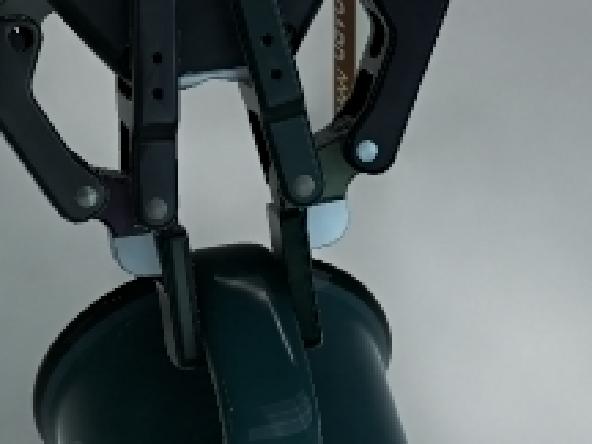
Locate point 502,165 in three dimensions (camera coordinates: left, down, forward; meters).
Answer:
(-0.067, -0.018, 1.312)

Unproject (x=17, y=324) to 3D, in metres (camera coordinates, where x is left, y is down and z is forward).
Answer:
(0.087, 0.032, 1.266)

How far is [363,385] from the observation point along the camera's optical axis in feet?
3.612

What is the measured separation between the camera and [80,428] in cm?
110.6

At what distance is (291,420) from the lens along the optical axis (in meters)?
1.038

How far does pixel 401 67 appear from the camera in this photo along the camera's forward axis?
1.050 meters

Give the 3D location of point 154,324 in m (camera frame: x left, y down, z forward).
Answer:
(0.038, 0.028, 1.100)

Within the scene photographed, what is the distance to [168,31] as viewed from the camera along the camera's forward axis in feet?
3.392

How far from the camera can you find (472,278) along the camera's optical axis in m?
1.278

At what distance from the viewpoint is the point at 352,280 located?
112.3cm

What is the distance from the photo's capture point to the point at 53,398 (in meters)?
1.124

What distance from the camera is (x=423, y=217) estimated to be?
129.6 cm
